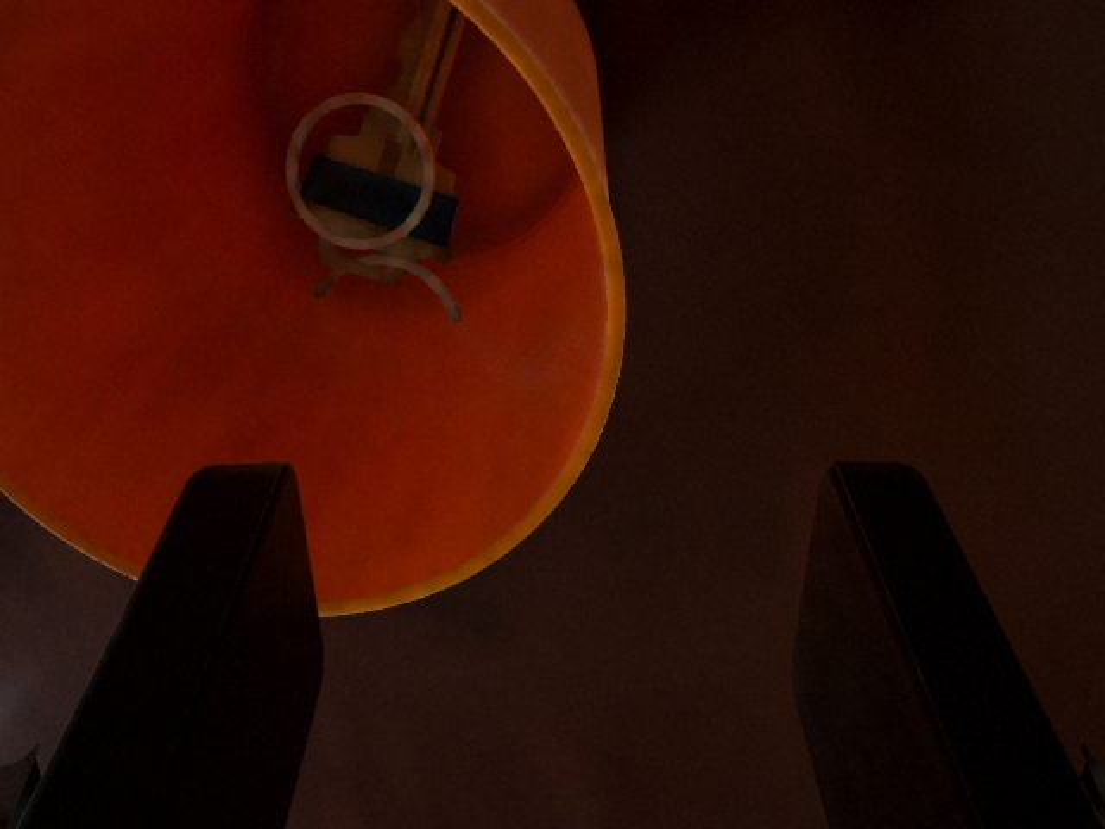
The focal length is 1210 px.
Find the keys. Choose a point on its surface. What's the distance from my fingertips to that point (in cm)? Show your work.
Where the fingertips would meet: at (552, 551), depth ≈ 9.0 cm
Keys: at (404, 183), depth ≈ 18.0 cm
Ahead = object depth - fingertip depth = 18.0 - 9.0 = 9.0 cm
Right of the fingertips ≈ -2.2 cm
Down from the fingertips ≈ -4.5 cm
Total distance = sqrt(ahead^2 + right^2 + down^2) = sqrt(9.0^2 + (-2.2)^2 + (-4.5)^2) = 10.3 cm
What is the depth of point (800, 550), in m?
0.227
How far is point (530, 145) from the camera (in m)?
0.193
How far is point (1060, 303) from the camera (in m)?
0.196
